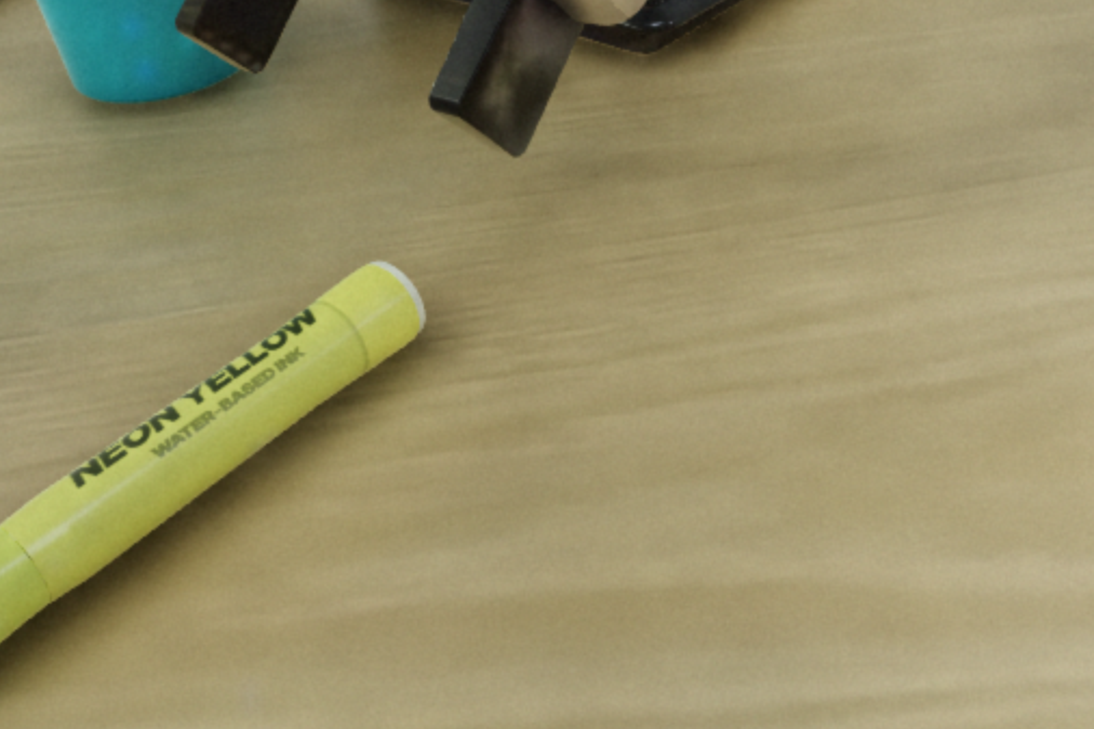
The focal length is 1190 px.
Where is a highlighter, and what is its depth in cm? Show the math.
Position in the image: (359, 323)
Opposite edges: (31, 560), (410, 281)
Span in the image = sqrt((410 - 31)^2 + (560 - 281)^2) = 471 px
Physical span ≈ 9.0 cm
Depth = focal length * physical span / span in the image = 1190 * 9.0 / 471 = 22.7 cm
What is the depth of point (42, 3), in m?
0.37
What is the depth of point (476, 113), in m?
0.20
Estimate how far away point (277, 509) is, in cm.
21.9
